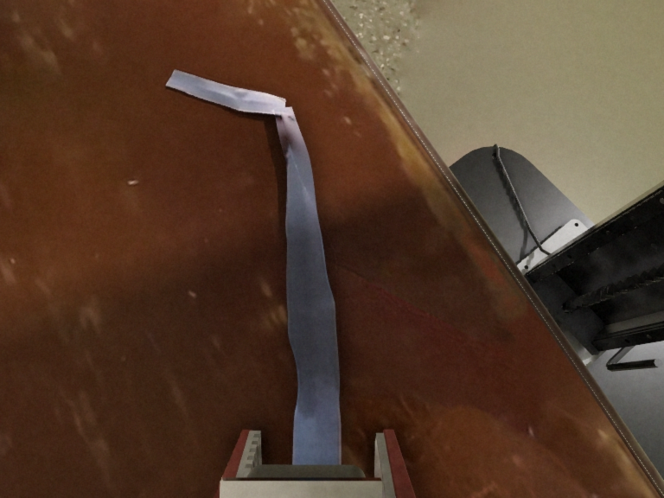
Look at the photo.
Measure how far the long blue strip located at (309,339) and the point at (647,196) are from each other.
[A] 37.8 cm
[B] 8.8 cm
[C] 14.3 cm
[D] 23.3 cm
A
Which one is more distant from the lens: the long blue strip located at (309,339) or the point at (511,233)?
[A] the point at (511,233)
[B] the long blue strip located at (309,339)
A
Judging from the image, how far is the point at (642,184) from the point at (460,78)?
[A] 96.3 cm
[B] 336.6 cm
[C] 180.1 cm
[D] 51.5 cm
D
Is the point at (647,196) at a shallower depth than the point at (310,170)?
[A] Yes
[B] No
B
